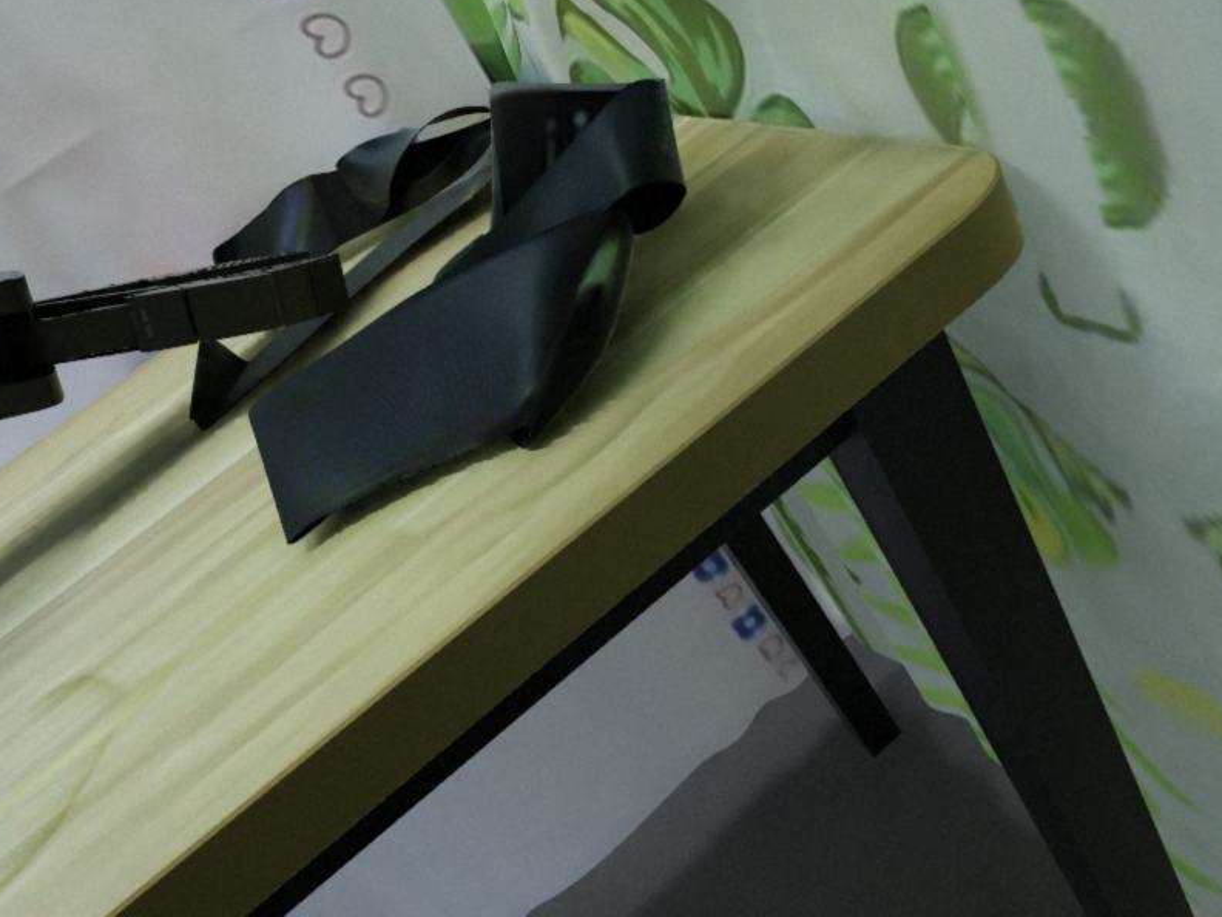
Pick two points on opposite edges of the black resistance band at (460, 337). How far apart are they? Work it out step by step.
True size ≈ 17.6 cm
Endpoints: (326, 518), (653, 78)
Apparent size = √((653 − 326)² + (518 − 78)²) = 548 px
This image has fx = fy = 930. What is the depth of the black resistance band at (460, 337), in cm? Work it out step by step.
Depth = focal length × true size / apparent size = 930 × 17.6 / 548 = 29.9 cm
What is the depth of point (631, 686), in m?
0.913
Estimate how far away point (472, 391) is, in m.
0.276
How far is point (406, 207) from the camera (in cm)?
53.4
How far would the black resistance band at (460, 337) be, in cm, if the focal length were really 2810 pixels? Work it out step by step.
Depth = focal length × true size / apparent size = 2810 × 17.6 / 548 = 90.2 cm
